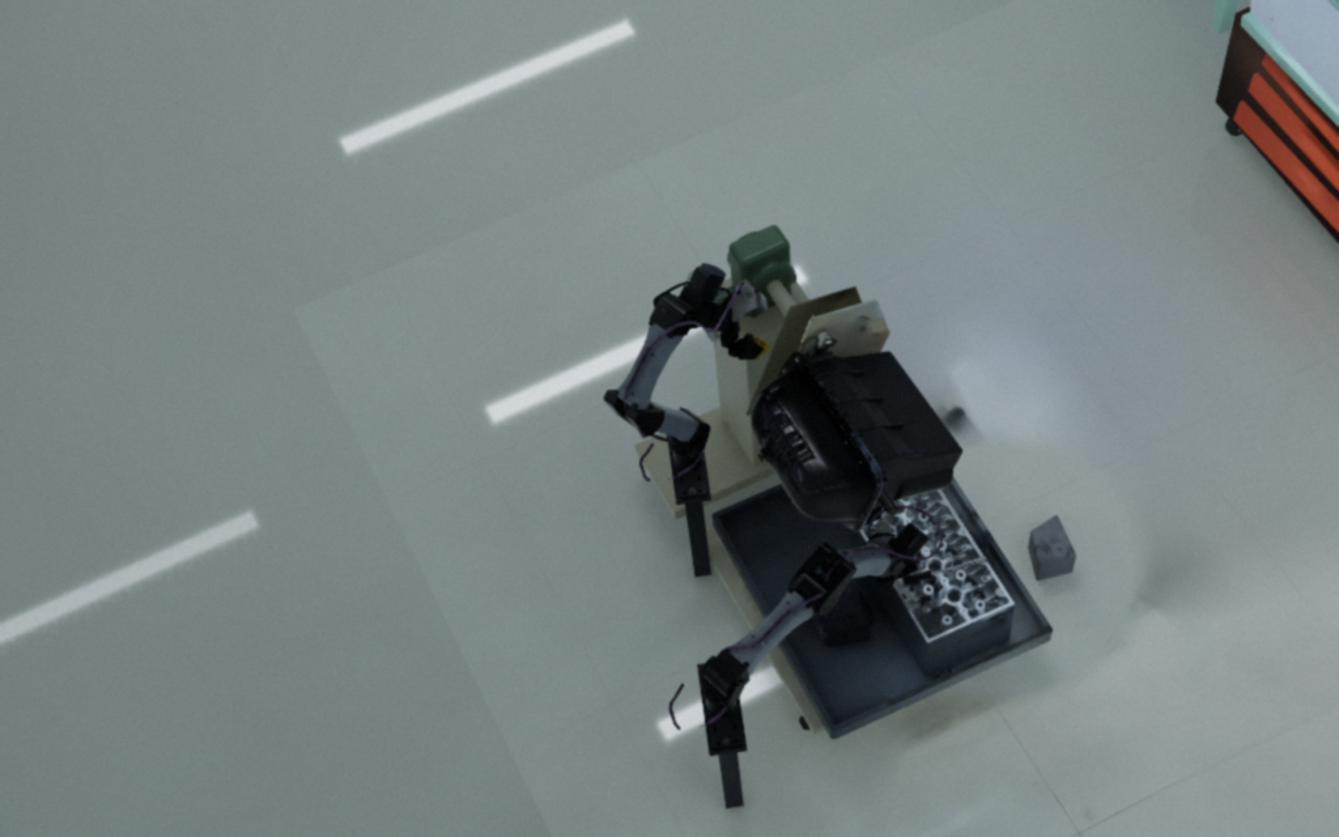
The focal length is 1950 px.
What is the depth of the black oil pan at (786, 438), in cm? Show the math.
Actual size ≈ 35.4 cm
Edges: (766, 386), (864, 525)
Size in pixels = √((864 - 766)² + (525 - 386)²) = 170 px
Distance = focal length · actual size / size in pixels = 1950 · 35.4 / 170 = 406.1 cm
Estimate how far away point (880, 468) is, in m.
3.944
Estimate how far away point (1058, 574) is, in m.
4.792
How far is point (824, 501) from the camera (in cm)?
393.8
